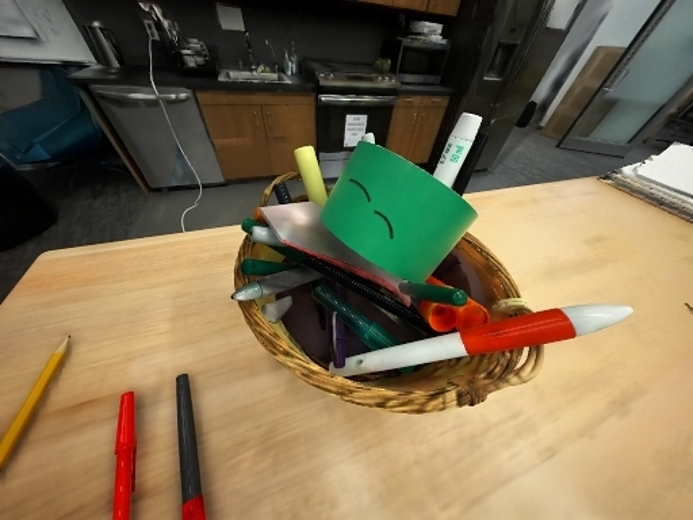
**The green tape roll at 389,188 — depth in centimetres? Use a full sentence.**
The depth of the green tape roll at 389,188 is 9.9 centimetres.

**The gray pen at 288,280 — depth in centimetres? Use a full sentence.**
The depth of the gray pen at 288,280 is 12.5 centimetres.

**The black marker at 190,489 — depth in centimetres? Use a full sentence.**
The depth of the black marker at 190,489 is 13.9 centimetres.

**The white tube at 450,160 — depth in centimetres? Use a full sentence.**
The depth of the white tube at 450,160 is 15.0 centimetres.

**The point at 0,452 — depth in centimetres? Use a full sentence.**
The depth of the point at 0,452 is 14.6 centimetres.

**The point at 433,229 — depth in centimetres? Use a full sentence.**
The depth of the point at 433,229 is 10.3 centimetres.

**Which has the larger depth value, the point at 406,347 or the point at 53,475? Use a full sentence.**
Of the point at 406,347 and the point at 53,475, the more distant from the viewpoint is the point at 53,475.

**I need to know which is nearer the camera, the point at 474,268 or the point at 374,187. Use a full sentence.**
Of the point at 474,268 and the point at 374,187, the one in front from the camera's view is the point at 374,187.

